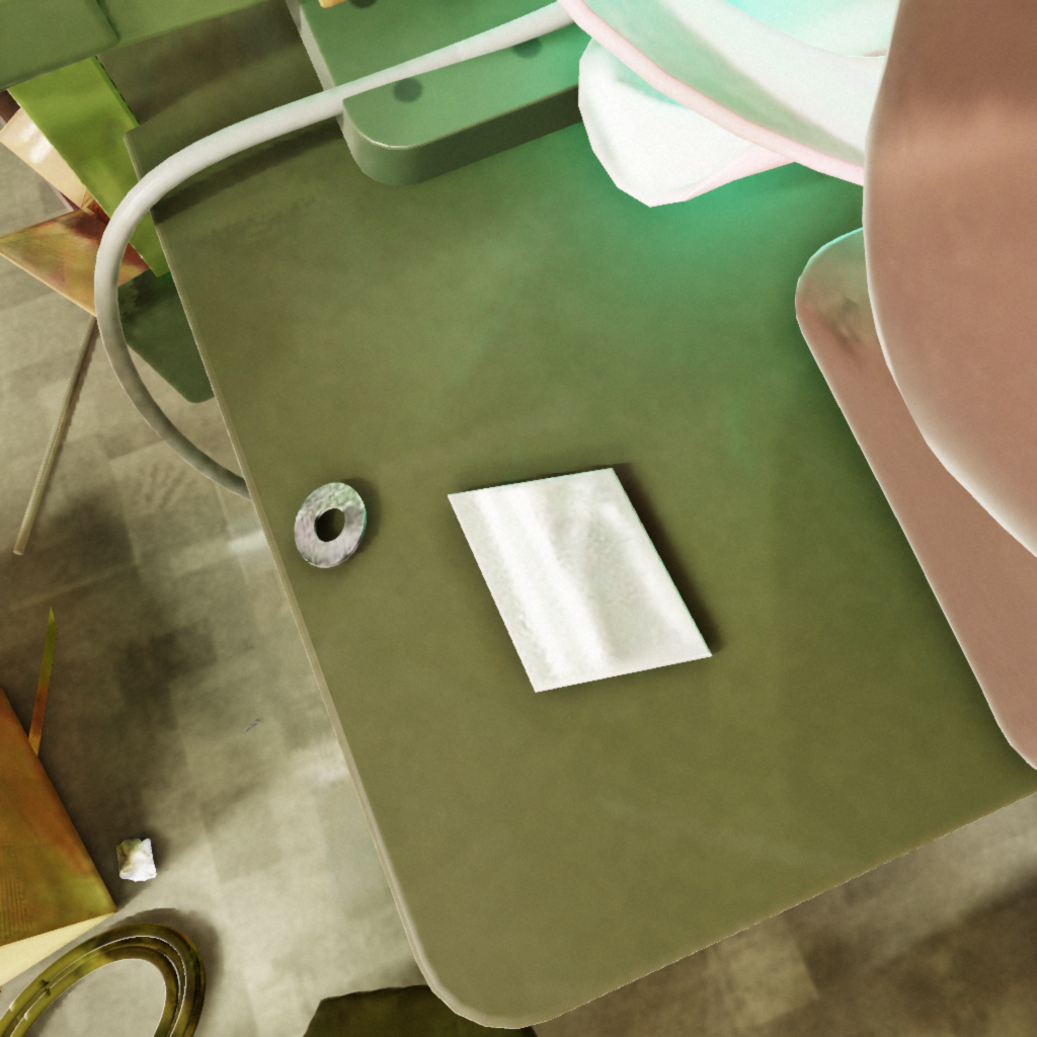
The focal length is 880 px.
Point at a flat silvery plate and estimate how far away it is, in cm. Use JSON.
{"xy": [579, 587], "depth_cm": 15.0}
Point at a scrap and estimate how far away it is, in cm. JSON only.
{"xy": [134, 851], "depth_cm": 85.8}
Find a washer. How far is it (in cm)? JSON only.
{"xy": [337, 496], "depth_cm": 15.7}
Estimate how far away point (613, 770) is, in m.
0.144
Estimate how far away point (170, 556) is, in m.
0.961
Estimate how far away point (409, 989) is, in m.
0.632
